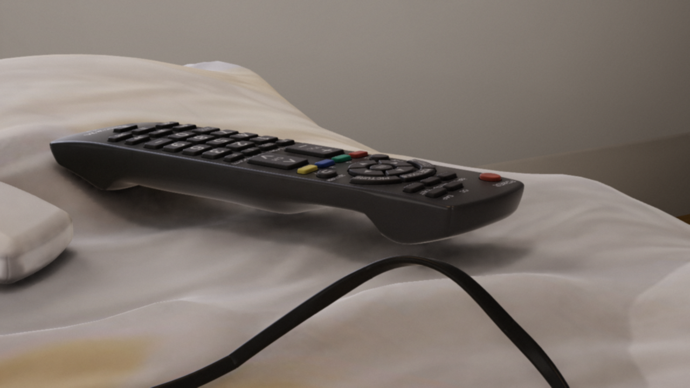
### What's the additional depth of the spot at (x=590, y=191) compared with the spot at (x=229, y=292)?
around 4.3 inches

### What's the depth of the black tv remote control at (x=201, y=164) in this frame?
around 29.1 inches

### Distance of the spot at (x=256, y=367) from the lens?
around 23.4 inches

### Could you estimate how far the spot at (x=303, y=332) is from the camera?
around 23.9 inches

### Depth estimate for the spot at (x=600, y=321), please.
around 24.2 inches

